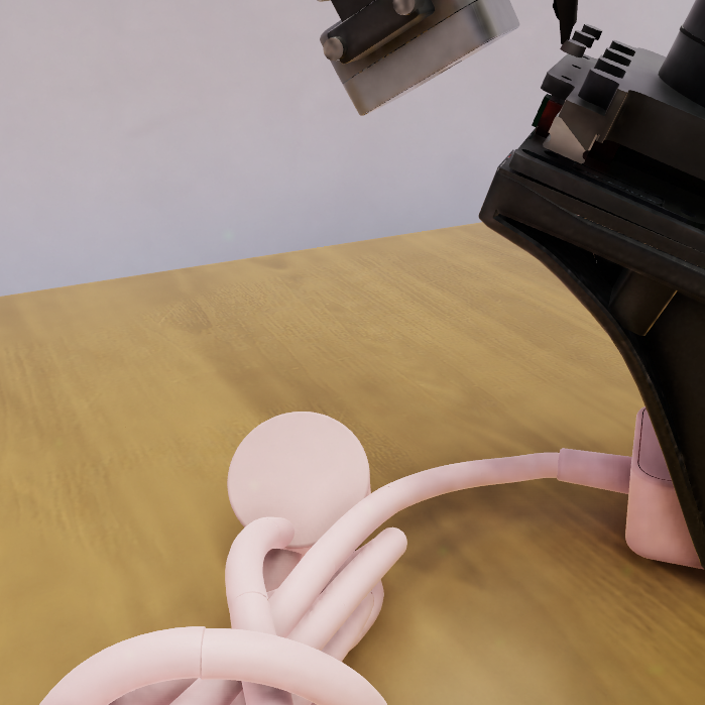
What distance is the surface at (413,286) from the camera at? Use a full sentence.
In this image, the depth of the surface at (413,286) is roughly 43.5 cm.

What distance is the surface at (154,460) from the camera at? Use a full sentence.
In this image, the depth of the surface at (154,460) is roughly 27.7 cm.

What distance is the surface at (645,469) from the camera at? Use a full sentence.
In this image, the depth of the surface at (645,469) is roughly 21.5 cm.

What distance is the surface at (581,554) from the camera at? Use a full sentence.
In this image, the depth of the surface at (581,554) is roughly 22.6 cm.

